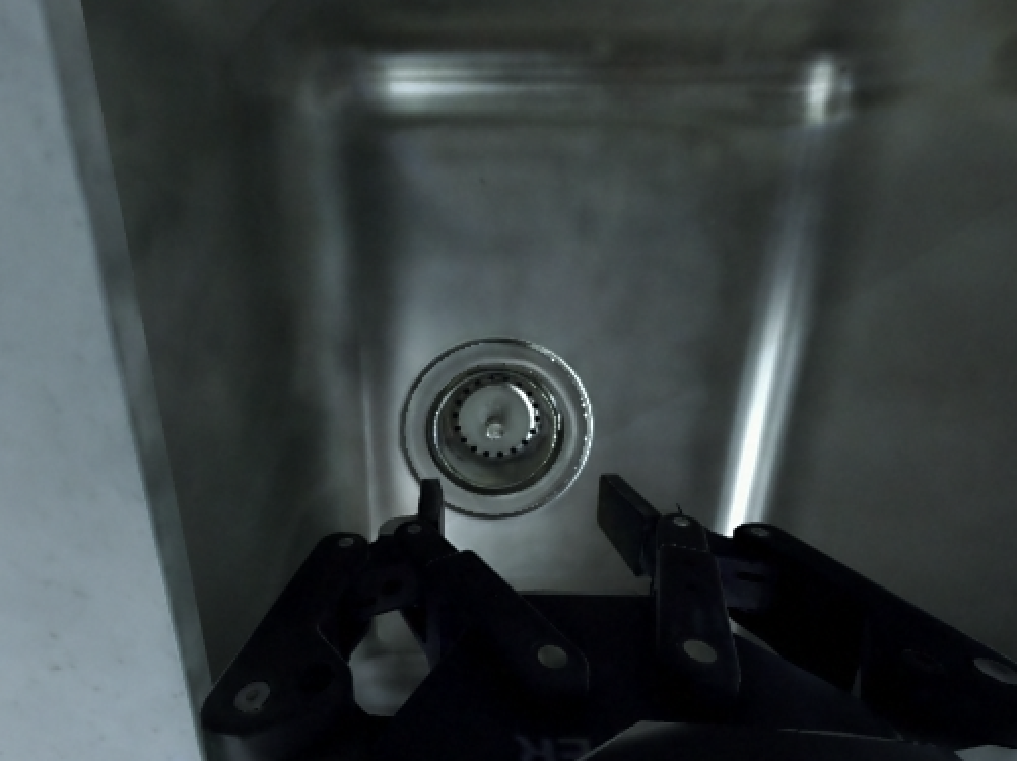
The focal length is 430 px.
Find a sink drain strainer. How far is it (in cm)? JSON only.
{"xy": [504, 447], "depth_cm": 29.9}
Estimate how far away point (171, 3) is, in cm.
13.2
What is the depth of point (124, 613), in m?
0.126
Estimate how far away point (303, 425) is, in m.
0.244
